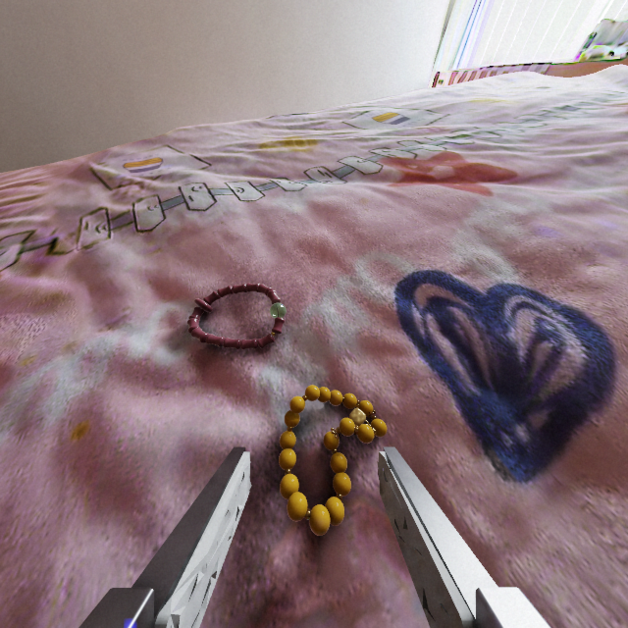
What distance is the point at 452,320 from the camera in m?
0.128

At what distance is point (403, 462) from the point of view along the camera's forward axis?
62mm

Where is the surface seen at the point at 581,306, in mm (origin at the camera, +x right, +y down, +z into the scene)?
(175, -5, 122)

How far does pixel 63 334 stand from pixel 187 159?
402 millimetres

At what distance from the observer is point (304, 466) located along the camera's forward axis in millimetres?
90

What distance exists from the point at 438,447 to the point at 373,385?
0.040 m

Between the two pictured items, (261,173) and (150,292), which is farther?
(261,173)

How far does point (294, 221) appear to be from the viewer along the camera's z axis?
0.677 ft

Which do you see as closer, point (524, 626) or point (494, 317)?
point (524, 626)

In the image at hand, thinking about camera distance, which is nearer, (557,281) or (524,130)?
(557,281)

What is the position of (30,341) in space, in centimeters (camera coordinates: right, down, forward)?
(-20.6, 2.0, 13.6)

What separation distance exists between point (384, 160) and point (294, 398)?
1.222 feet

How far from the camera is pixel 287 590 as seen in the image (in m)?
0.071

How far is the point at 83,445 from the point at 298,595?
119mm

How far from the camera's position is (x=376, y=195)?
0.748 feet

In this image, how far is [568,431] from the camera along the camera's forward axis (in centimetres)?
9.4

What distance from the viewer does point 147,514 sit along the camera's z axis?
79 mm

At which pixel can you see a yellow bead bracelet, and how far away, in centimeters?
(336,506), 7.5 centimeters

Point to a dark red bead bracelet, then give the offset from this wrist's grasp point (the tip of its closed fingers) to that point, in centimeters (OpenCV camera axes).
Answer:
[277, 308], offset (-2.6, -6.1, 6.1)
